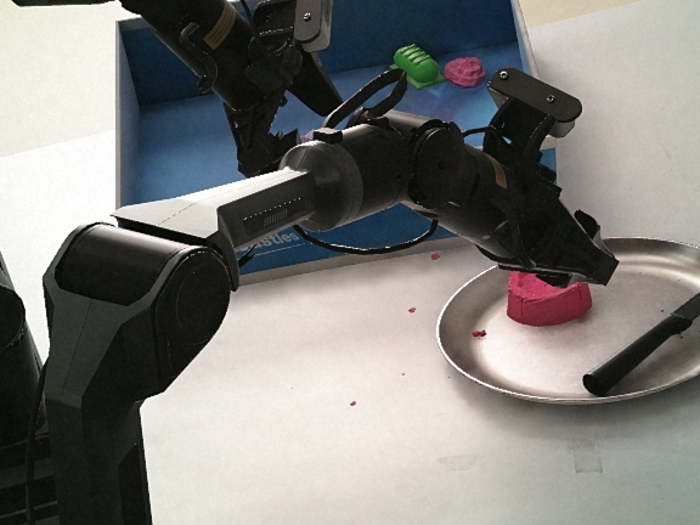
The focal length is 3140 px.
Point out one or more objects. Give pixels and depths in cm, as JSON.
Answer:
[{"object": "black knife", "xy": [621, 361], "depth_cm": 248.9}, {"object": "pink dough", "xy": [514, 305], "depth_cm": 259.9}, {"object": "green mould", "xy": [407, 56], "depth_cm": 302.2}]

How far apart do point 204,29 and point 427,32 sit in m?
0.695

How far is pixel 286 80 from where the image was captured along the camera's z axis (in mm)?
2422

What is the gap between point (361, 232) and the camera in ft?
8.910

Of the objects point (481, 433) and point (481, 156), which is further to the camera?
point (481, 433)

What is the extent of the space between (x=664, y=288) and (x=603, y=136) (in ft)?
0.964

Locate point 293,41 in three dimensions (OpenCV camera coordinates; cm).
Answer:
(-4.5, -17.4, 248.1)

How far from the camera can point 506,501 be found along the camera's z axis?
2.379 meters

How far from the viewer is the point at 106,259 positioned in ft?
6.092

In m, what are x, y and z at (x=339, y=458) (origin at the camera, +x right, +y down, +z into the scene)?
(-0.008, 0.154, 2.464)

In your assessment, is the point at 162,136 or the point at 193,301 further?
the point at 162,136

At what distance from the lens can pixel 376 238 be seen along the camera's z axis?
8.925 feet

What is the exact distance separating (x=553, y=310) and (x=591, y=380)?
4.77 inches

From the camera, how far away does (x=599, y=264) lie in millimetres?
2113

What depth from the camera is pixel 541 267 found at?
213.9cm

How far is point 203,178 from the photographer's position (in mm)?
2910

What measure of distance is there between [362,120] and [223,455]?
521 millimetres

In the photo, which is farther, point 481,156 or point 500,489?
point 500,489
